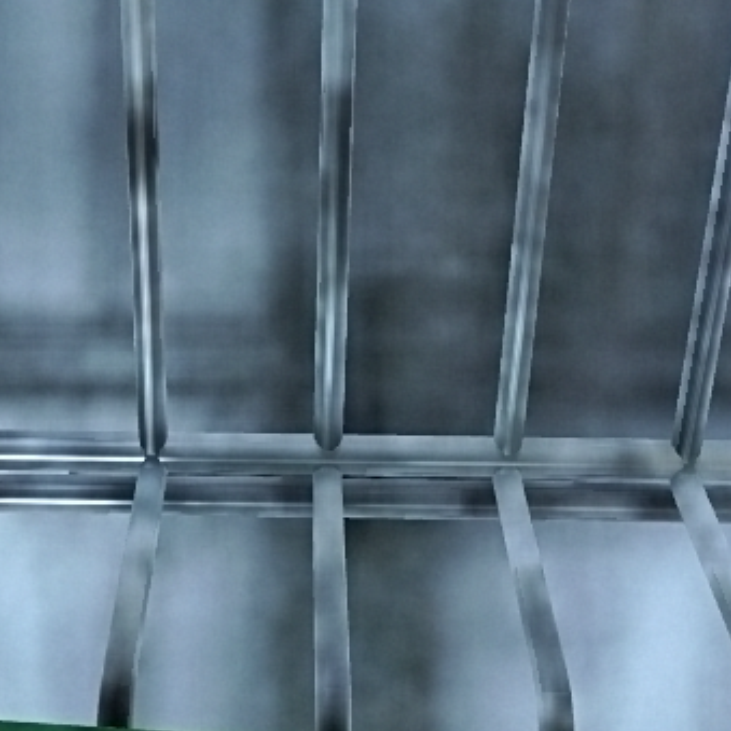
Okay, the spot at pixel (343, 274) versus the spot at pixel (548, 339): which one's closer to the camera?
Going with the spot at pixel (343, 274).

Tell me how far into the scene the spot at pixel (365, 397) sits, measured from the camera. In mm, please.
It's 154 mm away.

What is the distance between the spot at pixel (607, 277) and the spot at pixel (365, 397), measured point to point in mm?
Somewhere around 41 mm.

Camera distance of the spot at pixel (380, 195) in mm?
144 mm or so.

